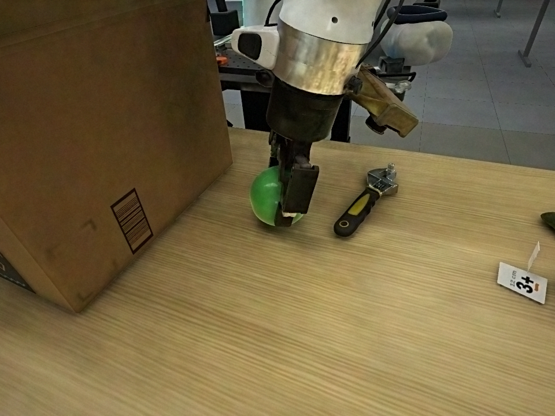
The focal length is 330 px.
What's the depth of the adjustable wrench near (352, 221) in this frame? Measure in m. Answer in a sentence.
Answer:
I'd estimate 0.426 m.
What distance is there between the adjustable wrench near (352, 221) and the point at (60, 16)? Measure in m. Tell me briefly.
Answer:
Somewhere around 0.360 m.
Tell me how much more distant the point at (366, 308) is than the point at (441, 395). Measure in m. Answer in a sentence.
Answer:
The point at (366, 308) is 0.068 m farther back.
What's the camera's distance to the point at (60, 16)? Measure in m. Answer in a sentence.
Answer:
It's roughly 0.274 m from the lens.
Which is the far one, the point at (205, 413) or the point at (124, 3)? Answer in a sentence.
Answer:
The point at (124, 3) lies farther out.
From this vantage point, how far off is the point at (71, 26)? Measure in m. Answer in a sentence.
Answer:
Its depth is about 0.287 m.
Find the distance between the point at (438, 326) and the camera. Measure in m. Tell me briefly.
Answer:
0.325 m, roughly.
